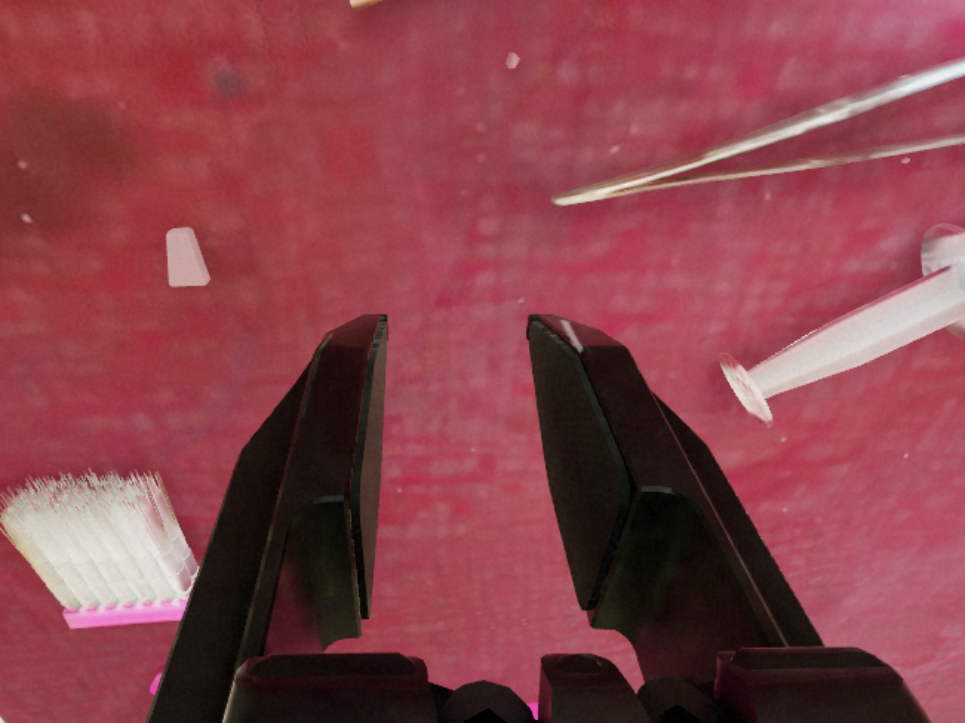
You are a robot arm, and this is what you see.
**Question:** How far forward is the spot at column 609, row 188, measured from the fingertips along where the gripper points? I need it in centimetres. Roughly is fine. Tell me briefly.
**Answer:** Around 4 centimetres forward.

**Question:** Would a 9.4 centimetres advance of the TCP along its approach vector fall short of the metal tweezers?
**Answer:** No.

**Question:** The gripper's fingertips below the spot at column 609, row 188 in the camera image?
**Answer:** Yes.

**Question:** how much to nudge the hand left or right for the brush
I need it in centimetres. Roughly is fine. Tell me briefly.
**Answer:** My estimate is 12 centimetres to the left.

